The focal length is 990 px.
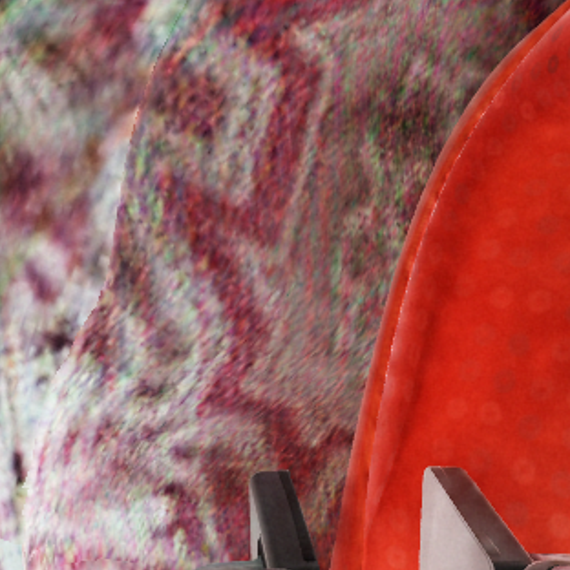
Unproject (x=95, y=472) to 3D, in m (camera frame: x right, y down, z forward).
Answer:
(-0.034, 0.034, 0.176)

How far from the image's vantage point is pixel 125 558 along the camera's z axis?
18.5cm

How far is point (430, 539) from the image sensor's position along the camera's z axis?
0.538ft

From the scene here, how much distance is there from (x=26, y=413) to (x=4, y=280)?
0.082ft

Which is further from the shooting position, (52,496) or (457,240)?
(457,240)

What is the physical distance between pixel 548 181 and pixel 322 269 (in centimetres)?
4.5

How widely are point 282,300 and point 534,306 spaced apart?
4.5 centimetres

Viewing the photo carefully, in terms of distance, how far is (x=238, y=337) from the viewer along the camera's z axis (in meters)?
0.184

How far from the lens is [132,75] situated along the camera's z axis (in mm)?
162

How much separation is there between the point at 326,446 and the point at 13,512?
0.087m

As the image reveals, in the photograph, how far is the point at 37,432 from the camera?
0.160 meters

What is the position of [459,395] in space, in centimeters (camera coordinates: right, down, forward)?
(3.1, 2.0, 18.3)

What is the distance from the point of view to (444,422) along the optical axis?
0.600ft

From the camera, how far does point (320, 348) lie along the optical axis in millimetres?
202

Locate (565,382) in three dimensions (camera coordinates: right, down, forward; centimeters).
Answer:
(4.7, 1.7, 17.3)

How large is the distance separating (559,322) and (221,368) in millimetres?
60

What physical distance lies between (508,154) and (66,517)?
0.359 feet

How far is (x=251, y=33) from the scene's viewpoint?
17.3 cm

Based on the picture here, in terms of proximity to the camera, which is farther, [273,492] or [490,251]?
[490,251]

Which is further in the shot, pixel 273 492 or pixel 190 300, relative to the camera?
pixel 190 300

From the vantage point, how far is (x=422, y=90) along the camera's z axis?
0.209 m
